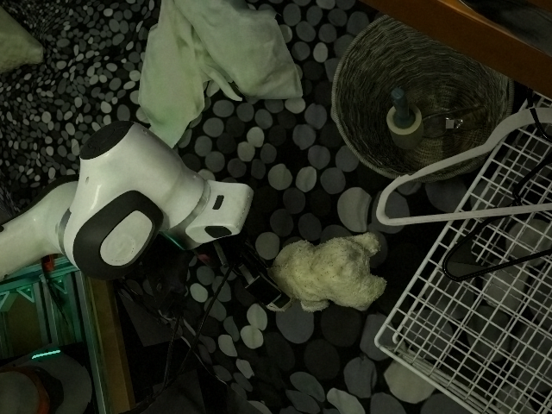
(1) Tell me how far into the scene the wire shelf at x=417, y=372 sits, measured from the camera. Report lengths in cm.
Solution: 88 centimeters
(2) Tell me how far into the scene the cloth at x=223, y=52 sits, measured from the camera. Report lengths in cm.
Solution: 131 centimeters
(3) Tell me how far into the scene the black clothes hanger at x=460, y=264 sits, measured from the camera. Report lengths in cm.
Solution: 89 centimeters
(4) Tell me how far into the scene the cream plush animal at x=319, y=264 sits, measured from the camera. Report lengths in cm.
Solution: 90 centimeters
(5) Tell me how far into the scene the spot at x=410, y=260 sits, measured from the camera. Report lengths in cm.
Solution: 125 centimeters
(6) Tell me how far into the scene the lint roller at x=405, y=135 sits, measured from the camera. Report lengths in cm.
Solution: 120 centimeters
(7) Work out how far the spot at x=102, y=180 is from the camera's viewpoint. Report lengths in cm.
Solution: 72 centimeters
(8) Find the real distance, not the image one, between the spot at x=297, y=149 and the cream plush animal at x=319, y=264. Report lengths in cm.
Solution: 48 centimeters
